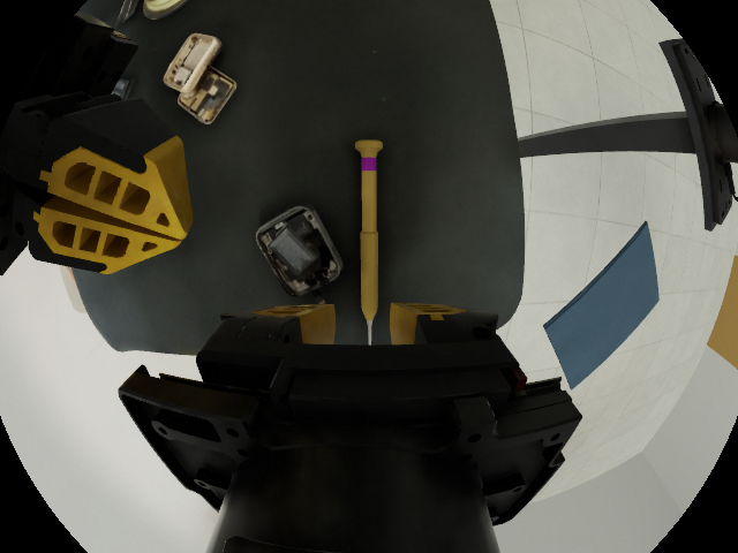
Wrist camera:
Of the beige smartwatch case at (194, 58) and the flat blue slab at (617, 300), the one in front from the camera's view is the beige smartwatch case.
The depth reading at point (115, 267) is 8 centimeters.
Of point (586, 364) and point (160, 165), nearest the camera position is point (160, 165).
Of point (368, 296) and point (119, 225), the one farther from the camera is point (368, 296).
